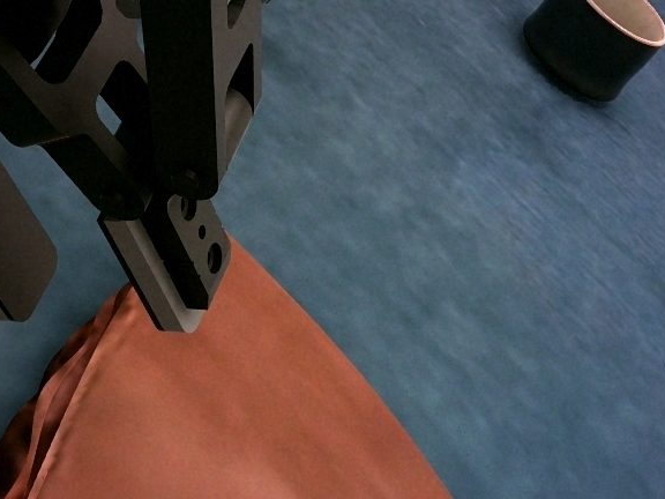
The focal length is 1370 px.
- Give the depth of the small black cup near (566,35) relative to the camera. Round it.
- Roughly 62 cm.
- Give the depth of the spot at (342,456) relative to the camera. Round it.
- Roughly 34 cm.
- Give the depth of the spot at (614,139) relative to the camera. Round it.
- Roughly 63 cm.
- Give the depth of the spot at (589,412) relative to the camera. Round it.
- Roughly 47 cm.
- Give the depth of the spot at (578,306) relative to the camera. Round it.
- Roughly 51 cm.
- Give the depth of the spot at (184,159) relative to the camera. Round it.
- Roughly 24 cm.
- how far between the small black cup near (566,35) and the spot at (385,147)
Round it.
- Around 15 cm.
